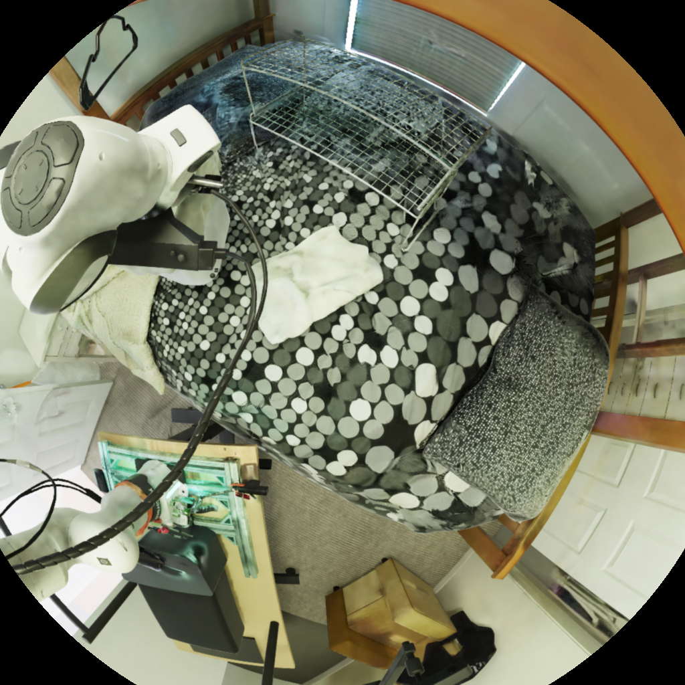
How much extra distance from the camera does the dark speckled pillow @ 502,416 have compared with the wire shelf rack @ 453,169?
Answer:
194 mm
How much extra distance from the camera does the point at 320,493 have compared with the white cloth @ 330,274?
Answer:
714 mm
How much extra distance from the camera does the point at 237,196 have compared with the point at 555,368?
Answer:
100 mm
